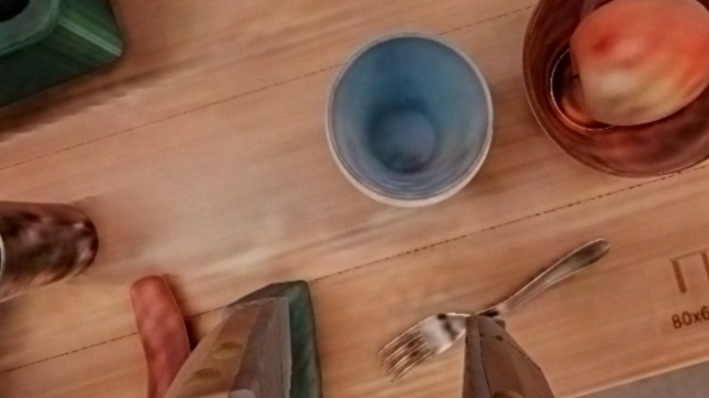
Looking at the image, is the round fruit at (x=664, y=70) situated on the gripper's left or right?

right

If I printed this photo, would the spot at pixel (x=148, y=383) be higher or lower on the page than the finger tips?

lower

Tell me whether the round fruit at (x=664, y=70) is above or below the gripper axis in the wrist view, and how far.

up 11.9 cm

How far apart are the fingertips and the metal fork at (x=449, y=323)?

14.1 cm

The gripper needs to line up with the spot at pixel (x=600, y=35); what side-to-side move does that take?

right 12.8 cm

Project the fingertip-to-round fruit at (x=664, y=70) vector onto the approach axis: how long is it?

6.4 cm

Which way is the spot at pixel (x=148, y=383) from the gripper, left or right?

left

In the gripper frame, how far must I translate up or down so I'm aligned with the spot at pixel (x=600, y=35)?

up 14.1 cm

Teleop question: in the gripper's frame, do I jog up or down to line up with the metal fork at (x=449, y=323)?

down

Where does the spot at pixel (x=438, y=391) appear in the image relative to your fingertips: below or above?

below

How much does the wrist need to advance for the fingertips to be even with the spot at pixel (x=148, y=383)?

9.1 cm

